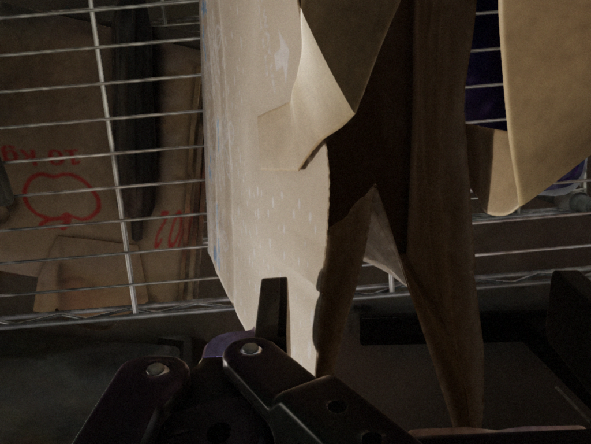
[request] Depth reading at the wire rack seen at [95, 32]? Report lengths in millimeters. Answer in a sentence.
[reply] The wire rack seen at [95, 32] is at a depth of 480 mm.
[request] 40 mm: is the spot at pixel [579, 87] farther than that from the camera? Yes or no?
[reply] yes
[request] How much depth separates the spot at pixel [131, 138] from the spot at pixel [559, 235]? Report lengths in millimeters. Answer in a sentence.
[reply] From the viewpoint, the spot at pixel [559, 235] is farther than the spot at pixel [131, 138] by approximately 798 mm.
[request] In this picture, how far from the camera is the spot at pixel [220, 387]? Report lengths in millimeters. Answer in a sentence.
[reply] The spot at pixel [220, 387] is at a depth of 112 mm.
